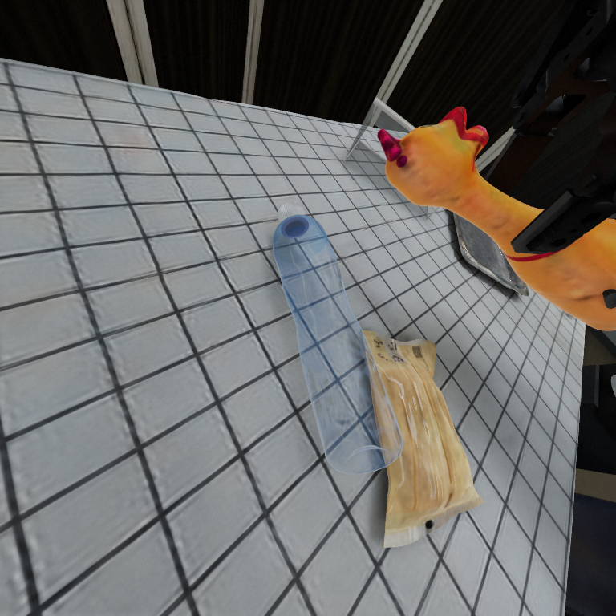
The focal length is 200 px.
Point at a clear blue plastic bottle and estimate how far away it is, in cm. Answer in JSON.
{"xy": [354, 390], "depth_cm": 12.8}
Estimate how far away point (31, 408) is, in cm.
11.1
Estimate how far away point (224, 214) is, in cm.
21.7
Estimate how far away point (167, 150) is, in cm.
22.4
